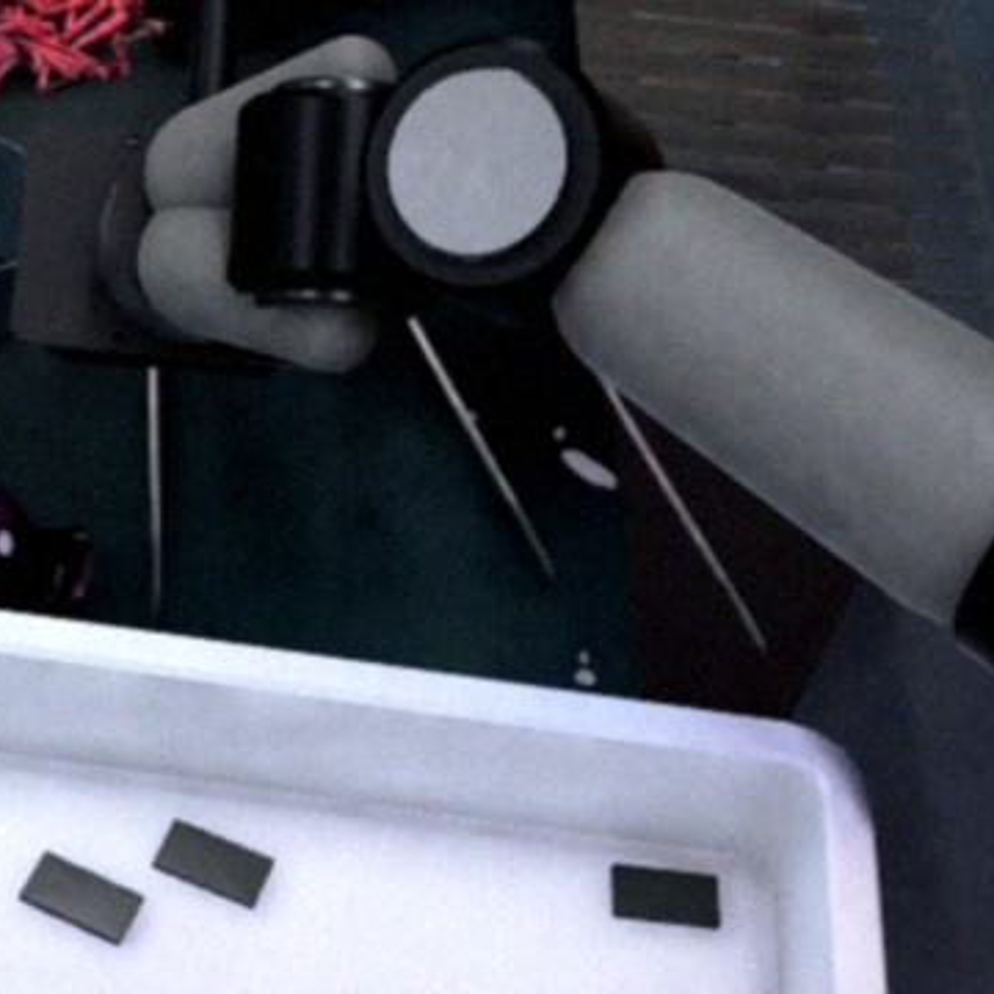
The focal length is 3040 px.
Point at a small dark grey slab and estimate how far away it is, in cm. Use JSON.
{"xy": [111, 909], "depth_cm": 76.2}
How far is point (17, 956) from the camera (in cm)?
75.3
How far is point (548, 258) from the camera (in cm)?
71.3
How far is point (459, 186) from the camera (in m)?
0.719
